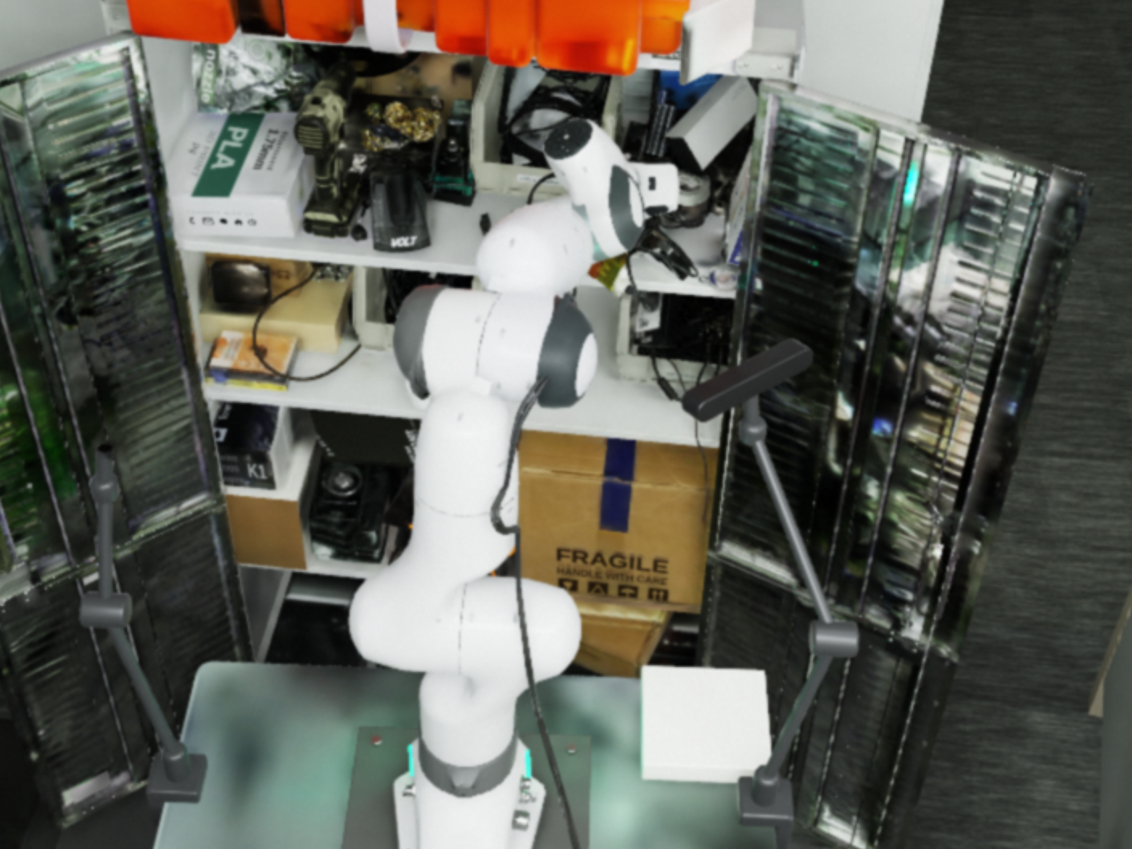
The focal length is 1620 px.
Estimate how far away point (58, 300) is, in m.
2.303
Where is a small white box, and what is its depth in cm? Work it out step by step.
Position in the image: (681, 720)
Endpoints: (641, 724), (769, 724)
Size in pixels = 769 - 641 = 128 px
Real size ~ 16.5 cm
Distance = focal length * real size / size in pixels = 1620 * 16.5 / 128 = 208.8 cm
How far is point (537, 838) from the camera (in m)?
1.979
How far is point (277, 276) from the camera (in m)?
2.686
